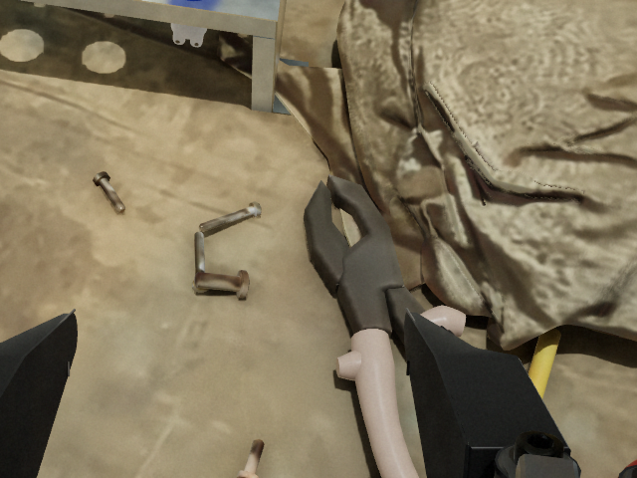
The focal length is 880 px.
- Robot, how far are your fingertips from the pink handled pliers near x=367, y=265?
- 229 millimeters
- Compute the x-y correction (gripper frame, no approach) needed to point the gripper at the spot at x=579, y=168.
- right 135 millimeters / down 24 millimeters
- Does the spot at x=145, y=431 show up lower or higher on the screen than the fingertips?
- lower
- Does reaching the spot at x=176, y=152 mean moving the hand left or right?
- left
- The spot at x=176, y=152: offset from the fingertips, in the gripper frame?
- left 40 millimeters / down 31 millimeters / forward 265 millimeters
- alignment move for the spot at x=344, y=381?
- right 37 millimeters / down 111 millimeters
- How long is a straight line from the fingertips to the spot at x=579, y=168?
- 246 millimeters
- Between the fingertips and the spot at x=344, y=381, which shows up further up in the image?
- the fingertips
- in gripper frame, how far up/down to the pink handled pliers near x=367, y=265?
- down 70 millimeters
